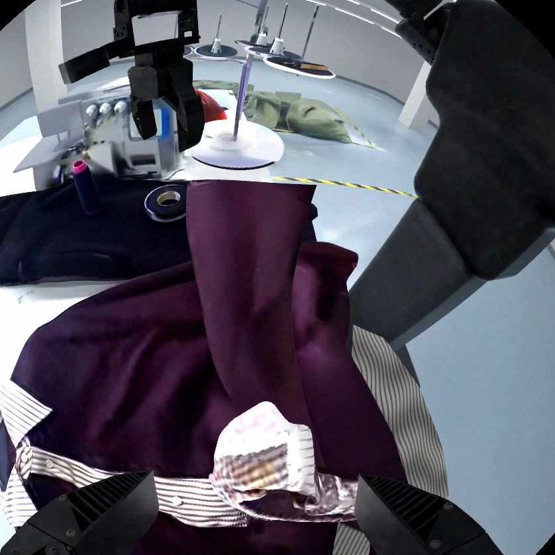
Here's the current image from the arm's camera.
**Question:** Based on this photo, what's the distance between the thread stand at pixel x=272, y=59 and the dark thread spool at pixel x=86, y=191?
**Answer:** about 0.40 metres

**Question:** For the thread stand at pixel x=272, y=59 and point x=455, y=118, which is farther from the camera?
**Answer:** the thread stand at pixel x=272, y=59

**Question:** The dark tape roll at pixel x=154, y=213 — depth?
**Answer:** about 0.38 metres

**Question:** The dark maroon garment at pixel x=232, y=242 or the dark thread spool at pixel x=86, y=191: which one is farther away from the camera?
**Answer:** the dark thread spool

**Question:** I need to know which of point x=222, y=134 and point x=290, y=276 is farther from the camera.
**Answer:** point x=222, y=134

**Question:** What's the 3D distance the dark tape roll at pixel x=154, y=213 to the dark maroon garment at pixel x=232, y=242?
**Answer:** about 0.20 metres

